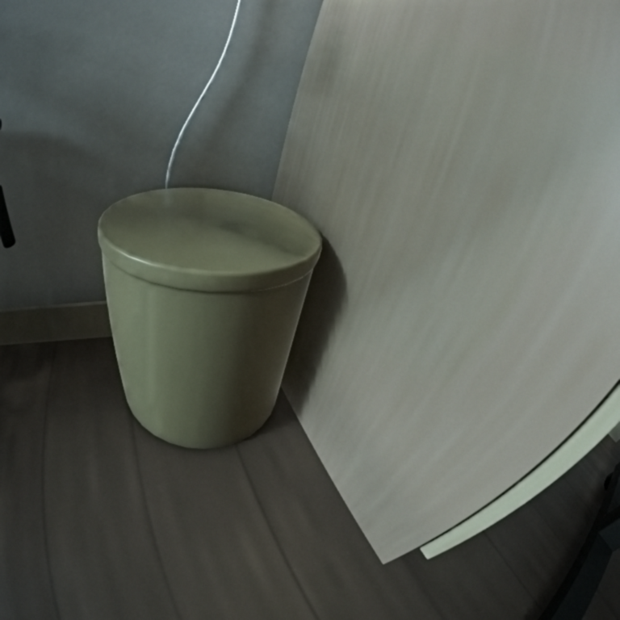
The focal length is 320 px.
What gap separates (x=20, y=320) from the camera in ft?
1.376

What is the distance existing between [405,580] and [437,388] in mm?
298

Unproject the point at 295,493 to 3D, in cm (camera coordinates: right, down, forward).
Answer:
(-2.1, 25.8, 39.9)

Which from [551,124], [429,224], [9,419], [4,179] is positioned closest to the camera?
[551,124]

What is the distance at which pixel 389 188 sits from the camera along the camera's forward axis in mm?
295

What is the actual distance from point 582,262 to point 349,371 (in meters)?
0.280

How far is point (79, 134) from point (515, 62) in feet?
1.721

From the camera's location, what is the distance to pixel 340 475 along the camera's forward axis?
40.8 centimetres

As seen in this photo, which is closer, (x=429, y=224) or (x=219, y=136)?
(x=429, y=224)

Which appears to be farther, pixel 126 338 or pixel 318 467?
pixel 318 467

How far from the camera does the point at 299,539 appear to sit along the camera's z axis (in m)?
0.341

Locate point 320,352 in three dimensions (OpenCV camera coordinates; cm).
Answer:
(1.5, 5.8, 43.3)

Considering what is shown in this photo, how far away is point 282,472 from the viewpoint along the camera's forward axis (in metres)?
0.423

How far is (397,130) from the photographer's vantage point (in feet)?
0.897

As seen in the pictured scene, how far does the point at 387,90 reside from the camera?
0.899 feet

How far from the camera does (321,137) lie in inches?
15.38

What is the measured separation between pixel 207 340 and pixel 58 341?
0.432m

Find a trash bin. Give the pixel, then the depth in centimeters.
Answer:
(194, 254), 27.3 centimeters
